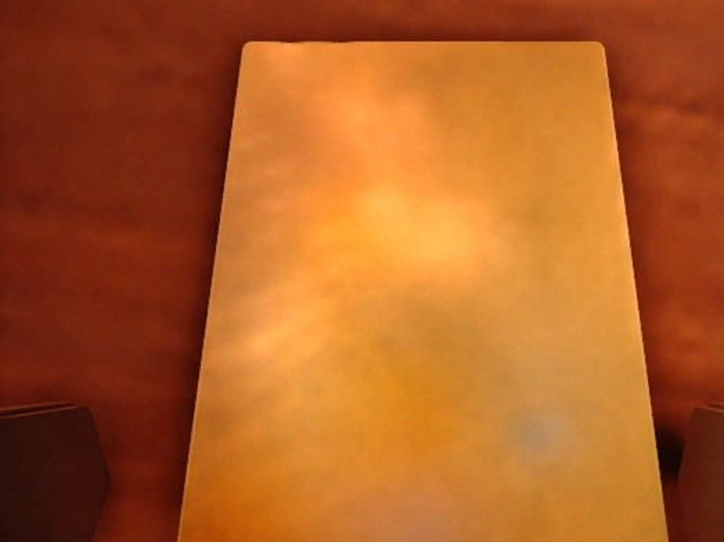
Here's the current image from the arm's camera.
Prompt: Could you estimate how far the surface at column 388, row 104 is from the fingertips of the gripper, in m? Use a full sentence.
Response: Measured at the fingertips, my distance to the surface at column 388, row 104 is 0.034 m.

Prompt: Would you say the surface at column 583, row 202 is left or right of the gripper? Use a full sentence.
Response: With the gripper as reference, the surface at column 583, row 202 sits to the right.

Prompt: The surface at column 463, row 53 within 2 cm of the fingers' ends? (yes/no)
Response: no

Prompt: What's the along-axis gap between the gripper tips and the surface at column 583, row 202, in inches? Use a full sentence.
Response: Counting only the direction the gripper points, the surface at column 583, row 202 is ahead of the jaw tips by 0.2 in.

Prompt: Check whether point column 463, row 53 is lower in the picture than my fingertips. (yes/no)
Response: No.

